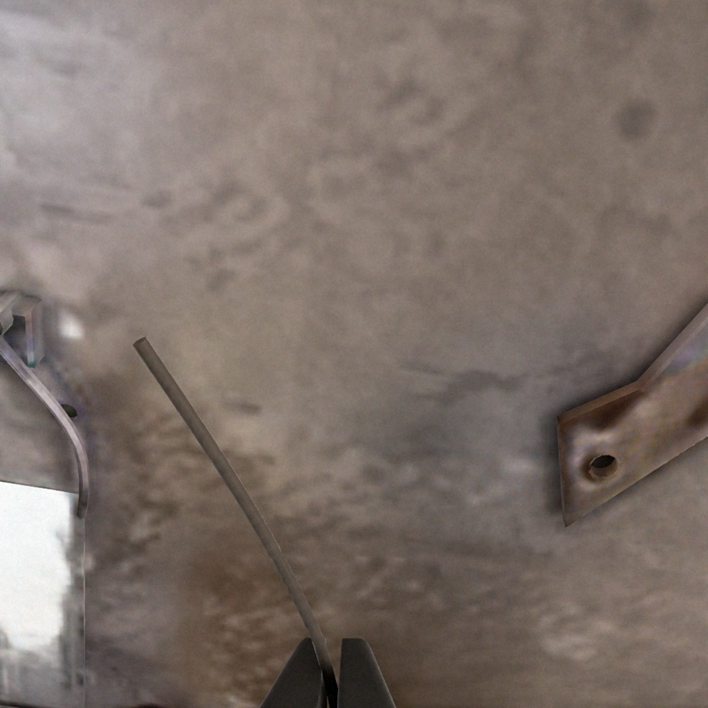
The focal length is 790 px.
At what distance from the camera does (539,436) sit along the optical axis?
117mm

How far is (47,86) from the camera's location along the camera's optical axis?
0.096 meters

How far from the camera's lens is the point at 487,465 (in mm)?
120

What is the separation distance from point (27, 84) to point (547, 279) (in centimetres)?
7.0

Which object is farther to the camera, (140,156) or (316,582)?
(316,582)

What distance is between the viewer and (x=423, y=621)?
137 millimetres

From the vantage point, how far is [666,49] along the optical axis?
0.091 m

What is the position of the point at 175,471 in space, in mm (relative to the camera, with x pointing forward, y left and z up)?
(123, 28, -18)

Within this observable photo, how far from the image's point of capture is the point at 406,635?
0.454 feet

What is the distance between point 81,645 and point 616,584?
0.094 meters

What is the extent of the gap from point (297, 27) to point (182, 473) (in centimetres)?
6.8

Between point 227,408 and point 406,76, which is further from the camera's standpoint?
point 227,408

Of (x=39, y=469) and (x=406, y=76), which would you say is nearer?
(x=406, y=76)

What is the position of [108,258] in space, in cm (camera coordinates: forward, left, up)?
(10.7, 3.3, 1.3)

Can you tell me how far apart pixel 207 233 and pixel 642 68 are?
0.057 metres

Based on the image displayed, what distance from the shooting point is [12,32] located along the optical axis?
0.306 feet

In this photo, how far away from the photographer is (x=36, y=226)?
105 millimetres

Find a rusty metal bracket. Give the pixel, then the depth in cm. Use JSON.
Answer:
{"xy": [665, 431], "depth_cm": 11.2}
